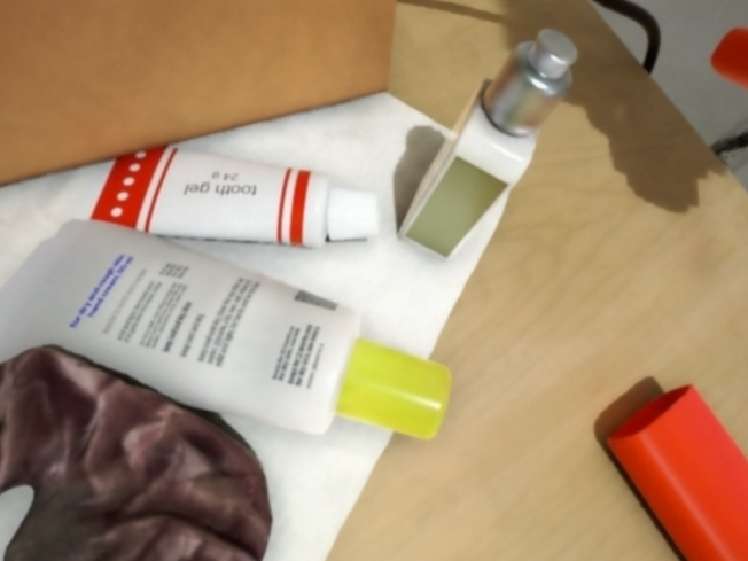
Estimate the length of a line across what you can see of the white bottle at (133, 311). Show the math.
Actual size: about 9.6 cm
Edge pixels: (3, 285), (351, 356)
Size in the image = sqrt((351 - 3)^2 + (356 - 285)^2) = 355 px
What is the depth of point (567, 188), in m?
0.227
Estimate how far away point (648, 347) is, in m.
0.203
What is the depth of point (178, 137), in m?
0.164
